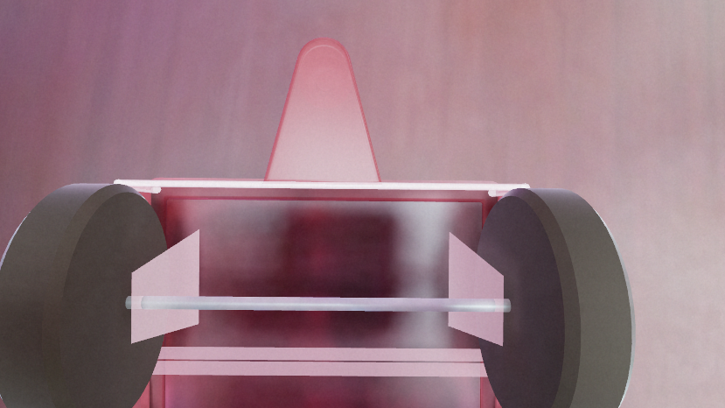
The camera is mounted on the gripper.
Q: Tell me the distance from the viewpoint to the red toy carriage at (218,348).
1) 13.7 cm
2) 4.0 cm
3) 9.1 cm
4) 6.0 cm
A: 3
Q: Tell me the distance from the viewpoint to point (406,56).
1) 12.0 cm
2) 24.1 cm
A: 2
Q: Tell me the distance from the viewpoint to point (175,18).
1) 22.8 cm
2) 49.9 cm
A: 1
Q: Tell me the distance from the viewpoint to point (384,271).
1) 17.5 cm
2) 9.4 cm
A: 2
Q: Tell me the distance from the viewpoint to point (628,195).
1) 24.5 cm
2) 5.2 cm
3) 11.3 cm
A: 1
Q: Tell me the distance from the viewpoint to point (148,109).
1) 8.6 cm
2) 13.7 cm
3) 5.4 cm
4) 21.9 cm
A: 4
